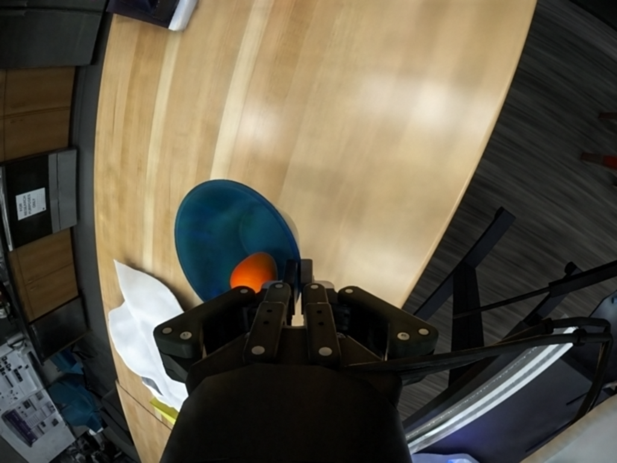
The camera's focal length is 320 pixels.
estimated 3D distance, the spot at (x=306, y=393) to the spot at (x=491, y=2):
339mm
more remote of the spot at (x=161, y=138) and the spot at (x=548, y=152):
the spot at (x=548, y=152)
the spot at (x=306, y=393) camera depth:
70mm
